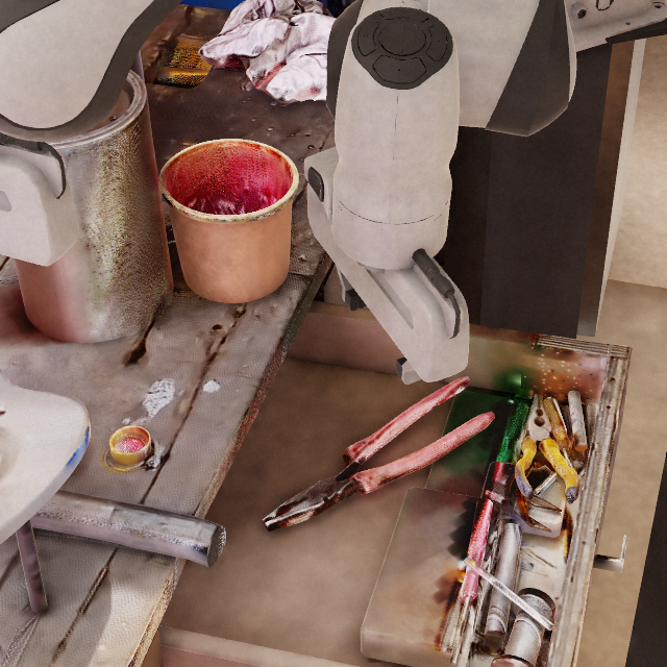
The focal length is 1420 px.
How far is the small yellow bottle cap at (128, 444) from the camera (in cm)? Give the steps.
Real size ≈ 3.3 cm
Opposite edges: (110, 449), (150, 439)
Size in the image = √((150 − 110)² + (449 − 439)²) = 41 px
Distance = focal length × real size ÷ size in the image = 1420 × 3.3 ÷ 41 = 114.3 cm
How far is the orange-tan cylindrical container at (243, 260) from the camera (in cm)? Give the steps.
Real size ≈ 14.8 cm
Opposite edges: (217, 139), (261, 298)
Size in the image = √((261 − 217)² + (298 − 139)²) = 165 px
Distance = focal length × real size ÷ size in the image = 1420 × 14.8 ÷ 165 = 127.4 cm
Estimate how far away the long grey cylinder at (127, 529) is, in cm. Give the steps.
Real size ≈ 3.1 cm
Opposite edges: (124, 544), (134, 503)
Size in the image = √((134 − 124)² + (544 − 503)²) = 42 px
Distance = focal length × real size ÷ size in the image = 1420 × 3.1 ÷ 42 = 104.8 cm
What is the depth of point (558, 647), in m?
1.03
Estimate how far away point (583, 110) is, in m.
1.66
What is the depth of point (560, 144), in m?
1.68
